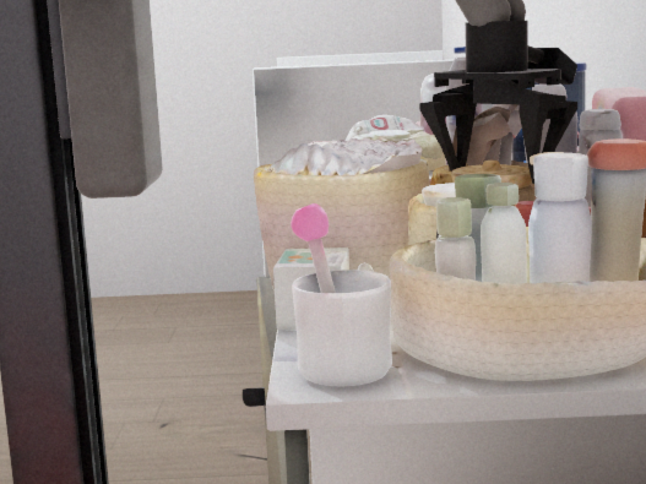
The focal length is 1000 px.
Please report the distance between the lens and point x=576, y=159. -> It's 2.2 ft away.
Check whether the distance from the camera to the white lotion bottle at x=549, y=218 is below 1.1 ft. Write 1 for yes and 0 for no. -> 0
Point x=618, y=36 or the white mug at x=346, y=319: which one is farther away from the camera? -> It's point x=618, y=36.
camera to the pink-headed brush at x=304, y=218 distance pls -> Approximately 2.4 ft.
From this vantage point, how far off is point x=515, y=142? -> Looks like 5.3 ft.
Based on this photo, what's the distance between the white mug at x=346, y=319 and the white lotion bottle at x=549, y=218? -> About 0.5 ft, straight-line.
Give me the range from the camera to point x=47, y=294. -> About 4.5 ft from the camera.
